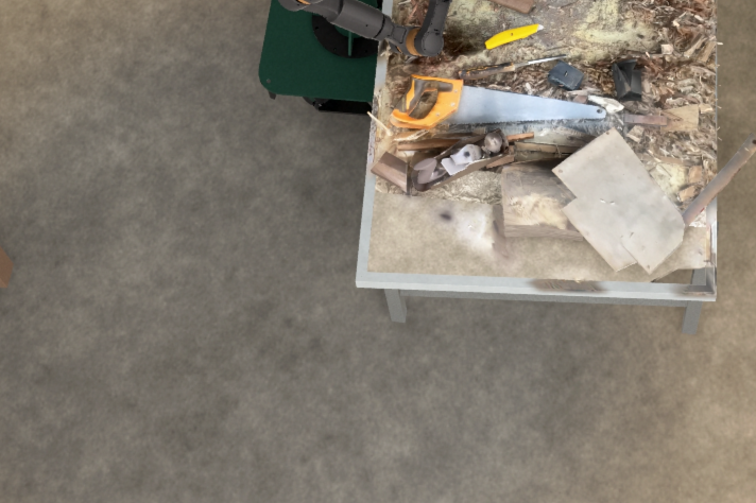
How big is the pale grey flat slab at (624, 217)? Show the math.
True size ≈ 32.9 cm
Endpoints: (574, 152), (660, 264)
Size in pixels = sqrt((660 - 574)^2 + (264 - 152)^2) = 141 px
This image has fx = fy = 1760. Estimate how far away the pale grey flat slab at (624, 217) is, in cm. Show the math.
Depth = focal length * true size / size in pixels = 1760 * 32.9 / 141 = 410.7 cm
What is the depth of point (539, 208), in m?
4.06
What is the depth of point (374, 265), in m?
4.11
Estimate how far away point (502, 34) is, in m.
4.34
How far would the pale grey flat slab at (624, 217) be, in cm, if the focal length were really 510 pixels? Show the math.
Depth = focal length * true size / size in pixels = 510 * 32.9 / 141 = 119.0 cm
